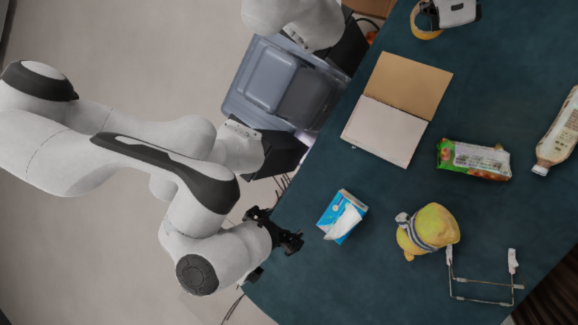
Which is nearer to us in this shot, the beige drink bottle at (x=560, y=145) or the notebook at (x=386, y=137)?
The beige drink bottle.

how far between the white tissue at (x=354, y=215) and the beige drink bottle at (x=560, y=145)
20.3 inches.

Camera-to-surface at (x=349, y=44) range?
41.2 inches.

